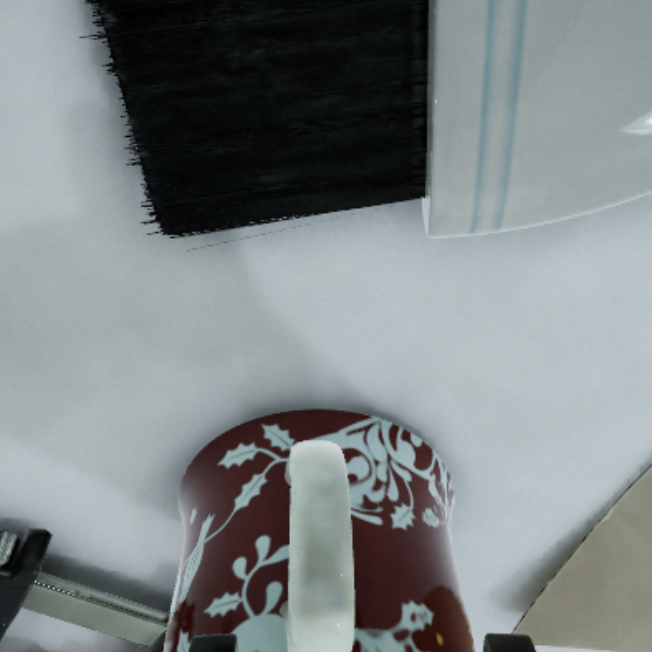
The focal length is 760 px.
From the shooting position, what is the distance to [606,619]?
301 millimetres

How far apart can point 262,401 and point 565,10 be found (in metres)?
0.14

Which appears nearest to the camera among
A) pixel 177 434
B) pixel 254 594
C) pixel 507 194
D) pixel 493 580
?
pixel 507 194

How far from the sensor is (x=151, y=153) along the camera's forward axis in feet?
0.52

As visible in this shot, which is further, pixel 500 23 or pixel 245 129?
pixel 245 129

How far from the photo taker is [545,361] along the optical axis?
0.22 meters

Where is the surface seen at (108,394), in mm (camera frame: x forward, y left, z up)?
(226, 65, -21)

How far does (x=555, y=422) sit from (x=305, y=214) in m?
0.12

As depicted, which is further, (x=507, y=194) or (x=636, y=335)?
(x=636, y=335)

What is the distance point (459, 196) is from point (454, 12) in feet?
0.12

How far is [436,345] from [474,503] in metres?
0.07

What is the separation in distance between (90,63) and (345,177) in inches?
2.42

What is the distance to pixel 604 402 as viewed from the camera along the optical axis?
9.17 inches

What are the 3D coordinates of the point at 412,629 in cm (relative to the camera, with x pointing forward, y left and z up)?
(18.4, -2.1, -7.2)

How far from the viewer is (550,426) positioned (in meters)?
0.24

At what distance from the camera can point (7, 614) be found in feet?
0.89

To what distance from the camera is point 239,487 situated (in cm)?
21.8

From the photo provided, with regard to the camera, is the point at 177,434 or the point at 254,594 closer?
the point at 254,594

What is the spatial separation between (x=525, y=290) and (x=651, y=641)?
19.2 centimetres

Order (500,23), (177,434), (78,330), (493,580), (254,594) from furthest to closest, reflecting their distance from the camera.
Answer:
(493,580) → (177,434) → (78,330) → (254,594) → (500,23)

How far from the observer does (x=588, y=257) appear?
0.652 ft

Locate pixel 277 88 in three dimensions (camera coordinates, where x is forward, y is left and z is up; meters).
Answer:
(0.149, 0.010, 0.047)

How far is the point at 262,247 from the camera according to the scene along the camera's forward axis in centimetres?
19.4
